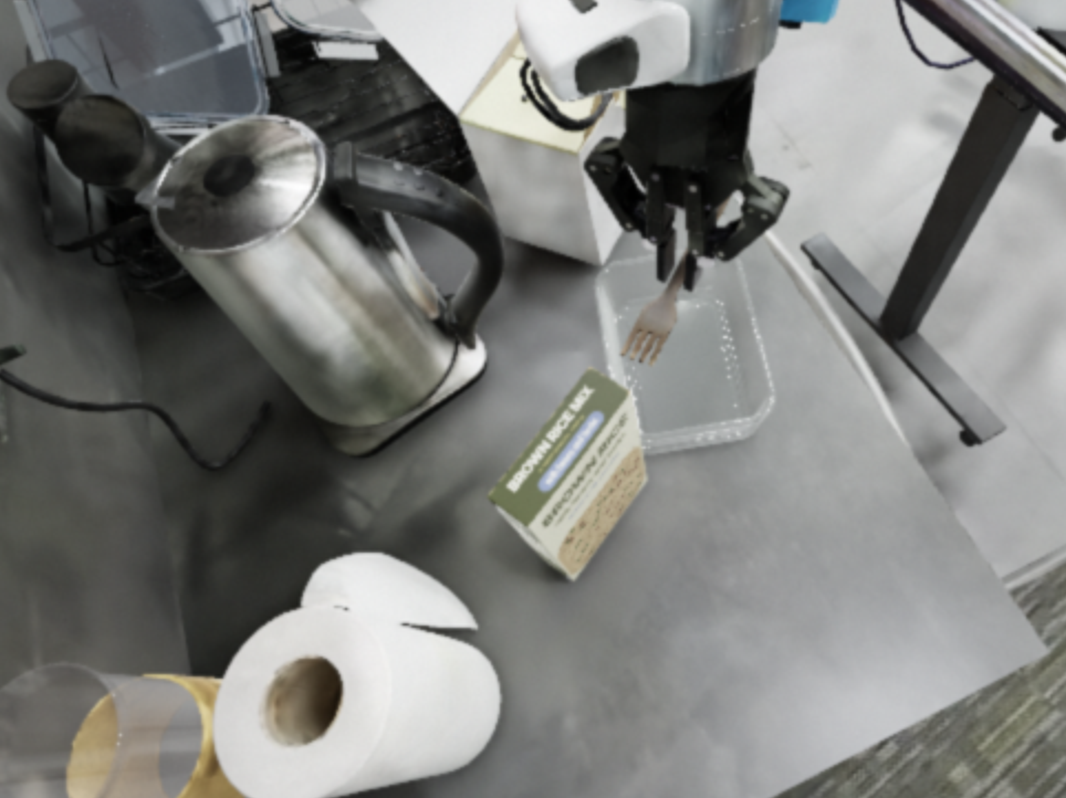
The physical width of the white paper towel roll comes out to 12.8cm.
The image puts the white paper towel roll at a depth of 33.7cm.
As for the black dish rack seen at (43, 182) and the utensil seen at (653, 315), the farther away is the black dish rack.
